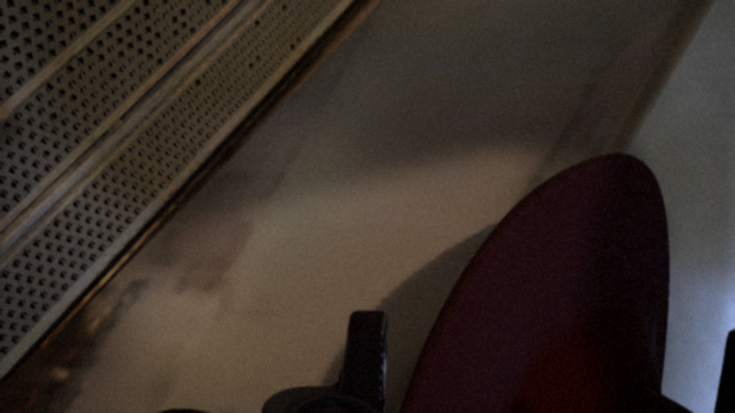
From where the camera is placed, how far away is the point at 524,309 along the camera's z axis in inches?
8.96

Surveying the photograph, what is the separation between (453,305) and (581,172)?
0.215ft

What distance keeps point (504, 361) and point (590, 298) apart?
0.167 feet

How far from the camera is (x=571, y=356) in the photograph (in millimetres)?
253

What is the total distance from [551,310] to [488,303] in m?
0.039

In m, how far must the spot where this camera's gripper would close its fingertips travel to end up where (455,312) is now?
0.030

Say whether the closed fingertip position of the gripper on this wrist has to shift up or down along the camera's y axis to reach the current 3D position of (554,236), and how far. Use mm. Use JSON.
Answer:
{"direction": "up", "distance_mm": 21}

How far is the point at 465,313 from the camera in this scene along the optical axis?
0.201 metres

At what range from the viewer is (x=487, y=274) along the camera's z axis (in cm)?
20.7

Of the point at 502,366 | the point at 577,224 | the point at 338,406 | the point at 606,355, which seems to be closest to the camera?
the point at 338,406

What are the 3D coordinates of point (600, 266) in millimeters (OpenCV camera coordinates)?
(70, 18, 262)

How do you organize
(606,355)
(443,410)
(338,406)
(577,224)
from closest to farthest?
1. (338,406)
2. (443,410)
3. (577,224)
4. (606,355)

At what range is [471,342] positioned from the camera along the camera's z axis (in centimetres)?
20.6

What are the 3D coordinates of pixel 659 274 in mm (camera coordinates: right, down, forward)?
(103, 24, 309)

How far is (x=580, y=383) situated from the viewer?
254mm

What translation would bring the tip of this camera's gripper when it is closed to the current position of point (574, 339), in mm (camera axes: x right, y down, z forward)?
(25, 10, 84)

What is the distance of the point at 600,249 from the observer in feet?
0.851

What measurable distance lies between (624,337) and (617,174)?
56 mm

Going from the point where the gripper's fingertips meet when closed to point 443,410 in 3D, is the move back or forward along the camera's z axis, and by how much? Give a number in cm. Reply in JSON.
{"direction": "forward", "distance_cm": 2.8}

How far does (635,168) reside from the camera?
0.268 meters

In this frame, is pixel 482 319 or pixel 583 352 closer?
pixel 482 319

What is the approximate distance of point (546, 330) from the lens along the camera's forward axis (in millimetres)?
241

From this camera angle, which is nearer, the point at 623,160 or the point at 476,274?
the point at 476,274

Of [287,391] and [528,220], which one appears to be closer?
[287,391]

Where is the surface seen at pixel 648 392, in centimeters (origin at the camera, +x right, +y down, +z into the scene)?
(9.0, 6.0, 28.2)

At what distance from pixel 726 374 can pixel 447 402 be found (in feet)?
0.208
